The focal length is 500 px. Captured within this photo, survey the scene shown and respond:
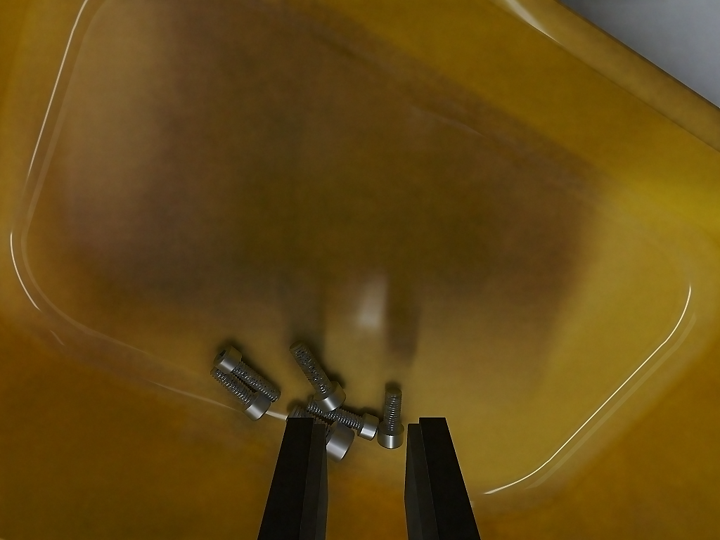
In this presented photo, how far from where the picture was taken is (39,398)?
15.2 centimetres

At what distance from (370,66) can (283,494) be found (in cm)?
10.7

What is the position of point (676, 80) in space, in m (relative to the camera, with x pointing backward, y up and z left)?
(-0.079, 0.030, -0.050)

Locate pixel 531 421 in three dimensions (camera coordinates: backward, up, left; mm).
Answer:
(-184, -56, -63)

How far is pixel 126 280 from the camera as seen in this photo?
161mm

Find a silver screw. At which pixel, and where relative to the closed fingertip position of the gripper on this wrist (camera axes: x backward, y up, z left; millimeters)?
(384,437), offset (-43, -8, -7)

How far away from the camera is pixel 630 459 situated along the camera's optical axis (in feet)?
0.560

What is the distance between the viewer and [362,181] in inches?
5.79

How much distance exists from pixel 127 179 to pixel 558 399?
0.530 ft

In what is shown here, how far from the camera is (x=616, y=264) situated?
0.518 feet

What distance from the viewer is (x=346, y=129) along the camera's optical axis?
141 mm

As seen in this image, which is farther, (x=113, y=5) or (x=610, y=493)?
(x=610, y=493)

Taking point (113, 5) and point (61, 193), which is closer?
point (113, 5)

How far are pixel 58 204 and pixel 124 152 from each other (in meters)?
0.028

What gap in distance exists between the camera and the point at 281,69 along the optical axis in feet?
0.441

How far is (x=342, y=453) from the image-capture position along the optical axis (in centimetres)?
17.3

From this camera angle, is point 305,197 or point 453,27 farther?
point 305,197

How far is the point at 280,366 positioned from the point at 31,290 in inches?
3.32
